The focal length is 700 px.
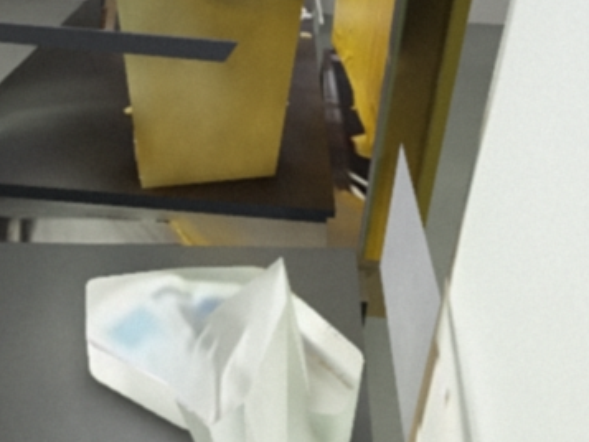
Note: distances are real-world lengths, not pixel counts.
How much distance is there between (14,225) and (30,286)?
0.11m

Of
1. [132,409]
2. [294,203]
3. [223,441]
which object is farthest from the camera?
[294,203]

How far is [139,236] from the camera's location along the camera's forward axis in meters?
0.58

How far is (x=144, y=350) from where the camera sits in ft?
1.34

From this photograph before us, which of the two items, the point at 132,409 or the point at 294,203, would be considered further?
the point at 294,203

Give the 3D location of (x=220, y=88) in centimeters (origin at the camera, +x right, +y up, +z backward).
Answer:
(-6.5, 11.6, -60.0)

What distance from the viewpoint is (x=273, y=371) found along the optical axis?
1.121ft

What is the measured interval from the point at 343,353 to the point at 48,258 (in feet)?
0.87

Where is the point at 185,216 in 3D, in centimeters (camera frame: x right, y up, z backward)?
(-9.7, 0.4, -61.4)

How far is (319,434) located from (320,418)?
0.038 feet

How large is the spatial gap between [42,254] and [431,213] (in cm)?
170.1

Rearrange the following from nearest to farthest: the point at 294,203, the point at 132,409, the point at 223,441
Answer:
1. the point at 223,441
2. the point at 132,409
3. the point at 294,203

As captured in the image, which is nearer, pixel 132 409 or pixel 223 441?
pixel 223 441

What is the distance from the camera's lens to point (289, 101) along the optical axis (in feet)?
2.72

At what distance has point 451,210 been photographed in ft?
7.05

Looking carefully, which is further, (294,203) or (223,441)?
(294,203)

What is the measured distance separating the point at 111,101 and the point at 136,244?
0.30m

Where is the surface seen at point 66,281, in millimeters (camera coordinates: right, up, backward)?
(-168, -44, -505)

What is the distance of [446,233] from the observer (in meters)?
2.03

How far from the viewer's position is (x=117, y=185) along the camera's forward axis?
2.048 ft

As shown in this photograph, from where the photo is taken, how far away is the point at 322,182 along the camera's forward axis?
66.0 centimetres

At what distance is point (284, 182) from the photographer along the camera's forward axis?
65.4 cm

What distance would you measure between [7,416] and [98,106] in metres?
0.46
